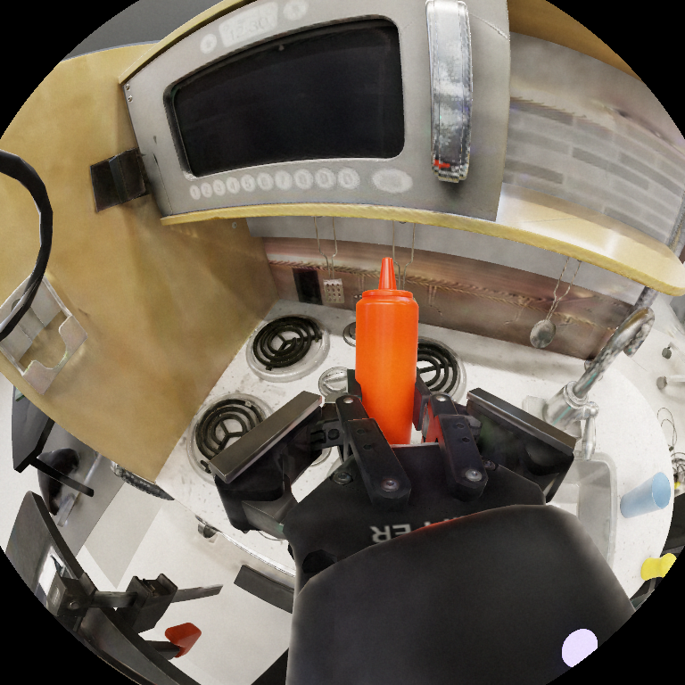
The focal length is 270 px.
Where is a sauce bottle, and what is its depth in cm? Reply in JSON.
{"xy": [399, 312], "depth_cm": 13.3}
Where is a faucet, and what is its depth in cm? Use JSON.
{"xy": [627, 331], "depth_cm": 15.5}
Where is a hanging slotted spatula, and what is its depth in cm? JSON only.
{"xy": [334, 282], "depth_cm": 35.9}
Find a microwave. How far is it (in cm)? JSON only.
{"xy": [406, 144], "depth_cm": 12.7}
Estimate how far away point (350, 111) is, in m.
0.13
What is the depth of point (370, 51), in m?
0.09
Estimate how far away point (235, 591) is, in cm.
53.6
